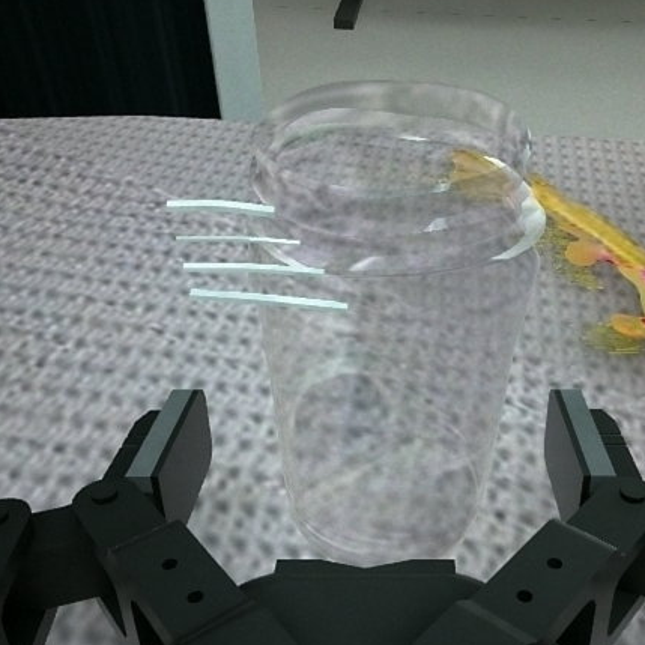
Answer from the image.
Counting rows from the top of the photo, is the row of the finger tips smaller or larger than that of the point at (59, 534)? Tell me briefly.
The row number is smaller for the finger tips.
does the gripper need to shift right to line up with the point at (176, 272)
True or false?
false
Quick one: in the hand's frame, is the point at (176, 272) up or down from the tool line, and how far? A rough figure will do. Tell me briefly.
Move the gripper 1 cm down.
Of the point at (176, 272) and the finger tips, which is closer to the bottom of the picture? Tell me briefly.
The finger tips are nearer the bottom of the picture than the point at (176, 272).
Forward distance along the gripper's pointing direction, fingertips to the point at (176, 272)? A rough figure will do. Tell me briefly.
Roughly 12 cm.
